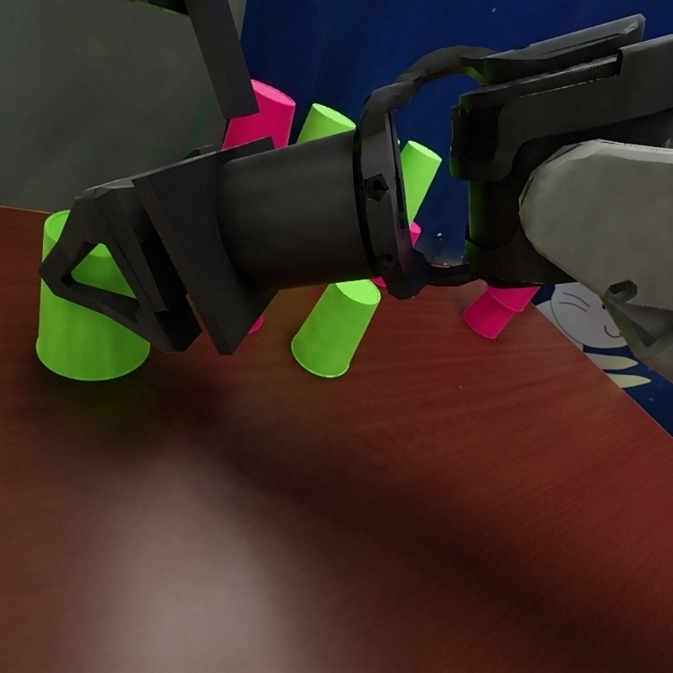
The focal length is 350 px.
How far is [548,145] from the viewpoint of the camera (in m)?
0.10

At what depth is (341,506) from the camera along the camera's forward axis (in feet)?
0.79

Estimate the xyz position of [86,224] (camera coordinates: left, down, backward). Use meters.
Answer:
(0.087, -0.039, -0.122)

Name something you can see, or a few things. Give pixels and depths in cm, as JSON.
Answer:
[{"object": "green cup", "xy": [315, 349], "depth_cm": 30.4}, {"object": "pink cup", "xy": [482, 322], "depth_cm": 49.8}]

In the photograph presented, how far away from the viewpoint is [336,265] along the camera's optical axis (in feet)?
0.44

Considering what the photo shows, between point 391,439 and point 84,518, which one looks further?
point 391,439

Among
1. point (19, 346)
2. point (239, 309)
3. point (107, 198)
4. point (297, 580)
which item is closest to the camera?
point (107, 198)

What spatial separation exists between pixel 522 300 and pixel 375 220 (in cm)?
42.2

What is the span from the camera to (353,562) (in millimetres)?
219

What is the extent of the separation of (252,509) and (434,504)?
0.14 m

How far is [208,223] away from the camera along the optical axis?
0.13m

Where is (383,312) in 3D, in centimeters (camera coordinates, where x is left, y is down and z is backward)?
(-5.9, -3.0, -44.1)

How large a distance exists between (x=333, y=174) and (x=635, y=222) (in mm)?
85

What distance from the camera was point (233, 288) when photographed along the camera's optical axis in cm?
13.9

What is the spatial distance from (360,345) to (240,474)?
188mm

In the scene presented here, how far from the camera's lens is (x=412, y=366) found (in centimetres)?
38.6

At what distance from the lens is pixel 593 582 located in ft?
0.93
